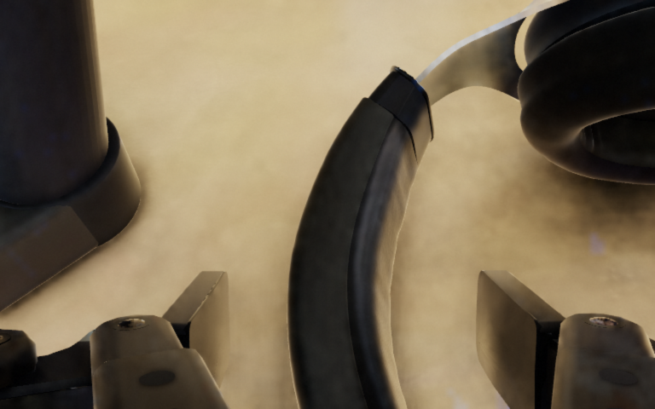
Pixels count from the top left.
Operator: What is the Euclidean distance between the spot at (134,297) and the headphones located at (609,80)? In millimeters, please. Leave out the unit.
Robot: 155
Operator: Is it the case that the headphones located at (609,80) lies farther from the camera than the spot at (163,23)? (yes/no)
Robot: No
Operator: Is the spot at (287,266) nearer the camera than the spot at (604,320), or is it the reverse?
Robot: spot at (604,320)
